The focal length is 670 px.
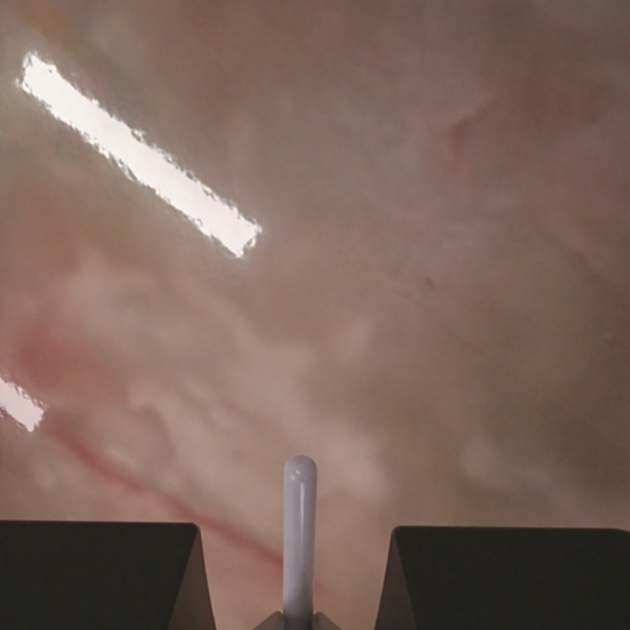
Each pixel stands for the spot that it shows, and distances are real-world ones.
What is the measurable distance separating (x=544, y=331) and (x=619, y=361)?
0.018 m

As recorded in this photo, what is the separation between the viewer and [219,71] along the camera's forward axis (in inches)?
6.21

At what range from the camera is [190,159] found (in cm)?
16.9

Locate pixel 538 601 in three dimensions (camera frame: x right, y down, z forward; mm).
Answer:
(14, 18, 43)

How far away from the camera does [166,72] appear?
0.531 feet

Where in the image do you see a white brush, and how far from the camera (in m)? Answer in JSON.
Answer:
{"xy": [301, 514], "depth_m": 0.127}

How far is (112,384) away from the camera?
207 mm

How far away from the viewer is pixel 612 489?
0.170m

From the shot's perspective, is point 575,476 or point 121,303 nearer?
point 575,476

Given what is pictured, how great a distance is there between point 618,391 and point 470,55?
0.085 meters

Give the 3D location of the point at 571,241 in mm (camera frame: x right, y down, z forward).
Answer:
(57, -16, 149)

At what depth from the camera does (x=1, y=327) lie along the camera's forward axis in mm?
212

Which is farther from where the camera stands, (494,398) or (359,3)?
(494,398)

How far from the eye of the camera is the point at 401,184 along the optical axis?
0.509 feet

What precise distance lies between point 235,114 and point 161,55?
2.3 cm

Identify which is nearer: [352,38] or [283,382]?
[352,38]

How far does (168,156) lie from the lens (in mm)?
171

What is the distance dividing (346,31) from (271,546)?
153 mm
